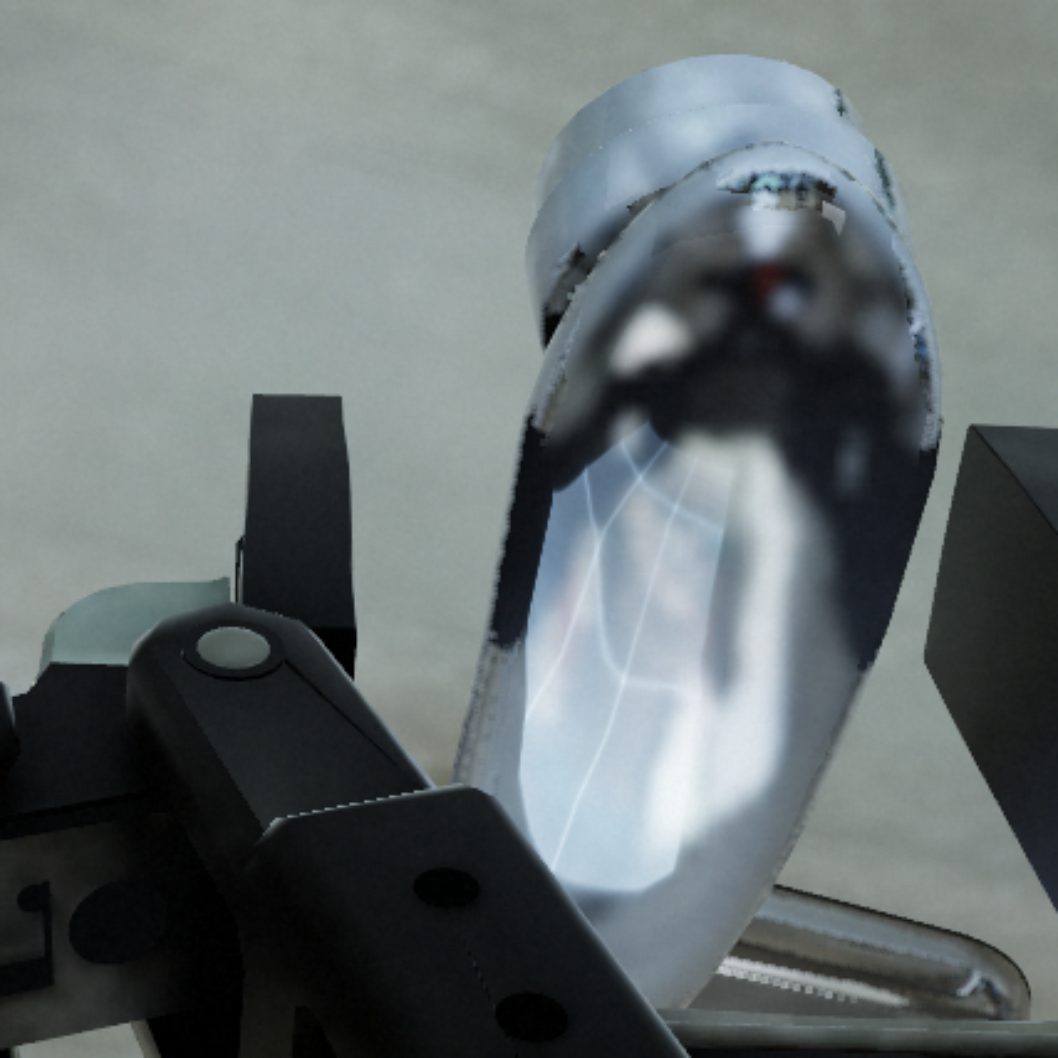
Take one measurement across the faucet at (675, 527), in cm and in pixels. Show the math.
Physical span ≈ 2.7 cm
Endpoints: (505, 503), (909, 561)
Span in the image = √((909 − 505)² + (561 − 503)²) = 408 px
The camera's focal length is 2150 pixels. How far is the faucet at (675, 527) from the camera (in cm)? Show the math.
Depth = focal length × physical span ÷ span in the image = 2150 × 2.7 ÷ 408 = 14.2 cm
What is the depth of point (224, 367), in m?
0.41
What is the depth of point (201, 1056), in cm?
12.4
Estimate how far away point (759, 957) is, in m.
0.39
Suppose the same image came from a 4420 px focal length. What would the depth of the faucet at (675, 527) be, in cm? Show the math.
Depth = focal length × physical span ÷ span in the image = 4420 × 2.7 ÷ 408 = 29.2 cm
